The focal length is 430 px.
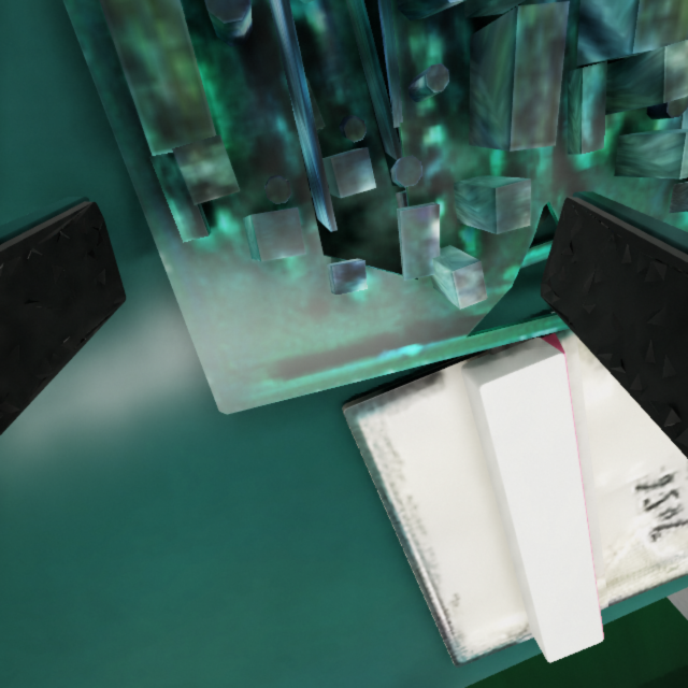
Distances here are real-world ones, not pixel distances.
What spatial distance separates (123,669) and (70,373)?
0.134 metres

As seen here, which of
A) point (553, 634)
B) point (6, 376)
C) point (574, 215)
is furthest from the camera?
point (553, 634)

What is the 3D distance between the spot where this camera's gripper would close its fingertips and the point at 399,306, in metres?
0.023

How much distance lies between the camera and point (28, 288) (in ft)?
0.220

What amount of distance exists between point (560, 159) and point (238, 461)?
0.125m

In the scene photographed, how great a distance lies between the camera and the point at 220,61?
79 millimetres

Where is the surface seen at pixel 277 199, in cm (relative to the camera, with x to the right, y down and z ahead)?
(-1.3, -2.9, 8.6)

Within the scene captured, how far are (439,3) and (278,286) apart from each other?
60mm

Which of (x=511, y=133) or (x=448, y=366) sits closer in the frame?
(x=511, y=133)

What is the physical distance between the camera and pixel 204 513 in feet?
0.483

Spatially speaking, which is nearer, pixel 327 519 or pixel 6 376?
pixel 6 376

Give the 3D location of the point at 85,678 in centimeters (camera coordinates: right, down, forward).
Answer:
(-10.4, 13.4, 17.1)

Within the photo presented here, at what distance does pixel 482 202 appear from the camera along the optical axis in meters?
0.086

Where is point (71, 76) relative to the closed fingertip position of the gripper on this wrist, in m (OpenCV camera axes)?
(-0.057, -0.038, 0.001)

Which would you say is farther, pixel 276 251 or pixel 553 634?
pixel 553 634

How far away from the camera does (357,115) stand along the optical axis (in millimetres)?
102

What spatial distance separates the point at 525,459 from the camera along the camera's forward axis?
138 mm

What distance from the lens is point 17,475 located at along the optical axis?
13.0 cm

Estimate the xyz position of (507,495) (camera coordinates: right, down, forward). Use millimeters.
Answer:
(55, 51, 143)

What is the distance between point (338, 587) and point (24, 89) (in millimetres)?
187

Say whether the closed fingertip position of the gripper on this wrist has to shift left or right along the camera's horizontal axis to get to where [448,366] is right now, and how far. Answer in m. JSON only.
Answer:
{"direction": "right", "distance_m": 0.036}

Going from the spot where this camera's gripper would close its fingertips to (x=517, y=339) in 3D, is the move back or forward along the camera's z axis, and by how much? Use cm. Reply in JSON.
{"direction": "forward", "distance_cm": 2.2}

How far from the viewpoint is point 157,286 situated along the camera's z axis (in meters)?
0.114

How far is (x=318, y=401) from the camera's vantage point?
0.137 m

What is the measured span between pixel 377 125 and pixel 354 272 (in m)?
0.042

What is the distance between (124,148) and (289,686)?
22.6 centimetres

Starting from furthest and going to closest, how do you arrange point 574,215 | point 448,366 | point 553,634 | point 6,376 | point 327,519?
point 553,634
point 327,519
point 448,366
point 574,215
point 6,376
